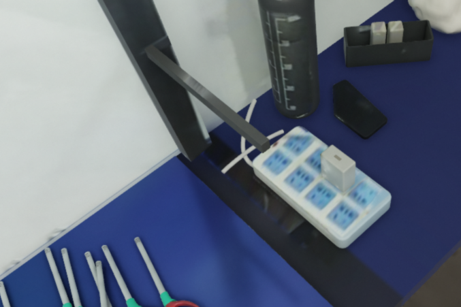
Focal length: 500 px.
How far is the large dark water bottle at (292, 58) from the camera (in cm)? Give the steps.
Real size ~ 8.2 cm
Edges: (267, 60), (317, 57)
Apparent size = sqrt((317 - 267)**2 + (60 - 57)**2) = 50 px
Distance = focal length * real size / apparent size = 500 * 8.2 / 50 = 82.0 cm
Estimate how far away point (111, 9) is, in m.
0.576
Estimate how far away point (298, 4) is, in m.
0.700
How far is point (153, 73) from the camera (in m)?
0.674
